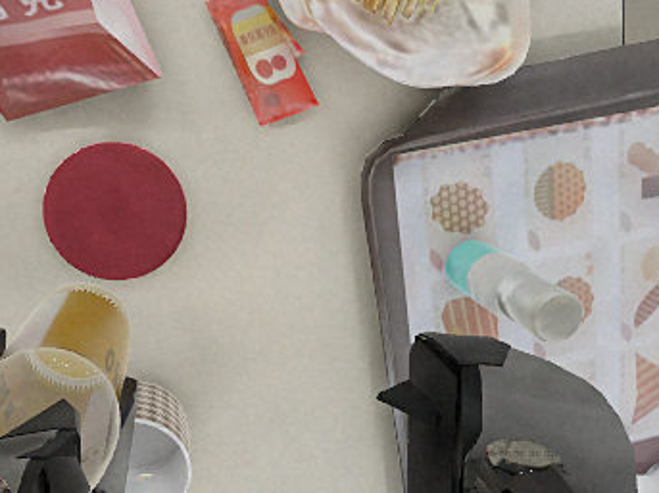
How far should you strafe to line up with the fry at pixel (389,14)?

8.2 centimeters to the right or so.

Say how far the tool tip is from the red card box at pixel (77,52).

Around 26.6 centimeters, I'd say.

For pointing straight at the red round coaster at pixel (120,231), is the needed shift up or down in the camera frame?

Up in the wrist-cam view.

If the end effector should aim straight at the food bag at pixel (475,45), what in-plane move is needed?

About 12.6 centimeters to the right and 13.3 centimeters up.

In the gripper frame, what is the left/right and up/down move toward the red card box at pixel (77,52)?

The in-plane displacement from the gripper axis to the red card box at pixel (77,52) amounts to 9.4 centimeters to the left and 12.7 centimeters up.

